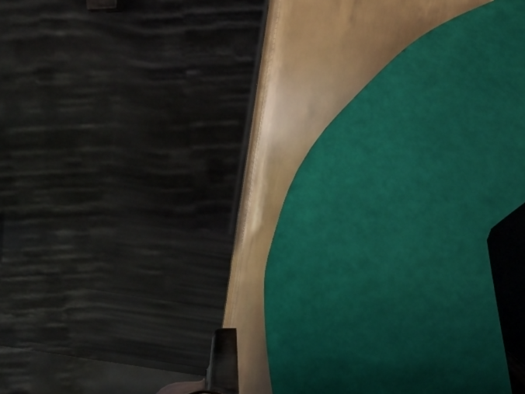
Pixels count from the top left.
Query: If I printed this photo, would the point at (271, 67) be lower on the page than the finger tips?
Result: no
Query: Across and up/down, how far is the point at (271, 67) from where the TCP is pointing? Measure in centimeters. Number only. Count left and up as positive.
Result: (2.0, 8.3)
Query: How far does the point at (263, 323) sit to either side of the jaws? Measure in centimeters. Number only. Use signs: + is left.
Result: 2.2
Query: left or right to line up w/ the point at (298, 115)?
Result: left
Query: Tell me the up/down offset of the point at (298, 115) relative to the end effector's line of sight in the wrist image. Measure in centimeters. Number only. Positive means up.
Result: 6.9
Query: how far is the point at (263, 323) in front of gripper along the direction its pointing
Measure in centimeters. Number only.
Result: 2.5
